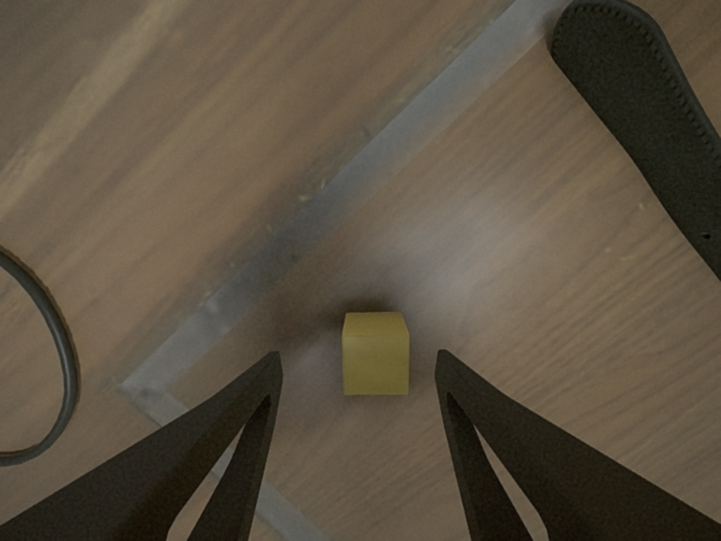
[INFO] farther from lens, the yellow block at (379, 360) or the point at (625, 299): point at (625, 299)
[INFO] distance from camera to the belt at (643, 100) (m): 0.102
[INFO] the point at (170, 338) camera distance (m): 0.137
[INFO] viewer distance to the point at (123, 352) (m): 0.139
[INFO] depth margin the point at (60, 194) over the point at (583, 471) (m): 0.078
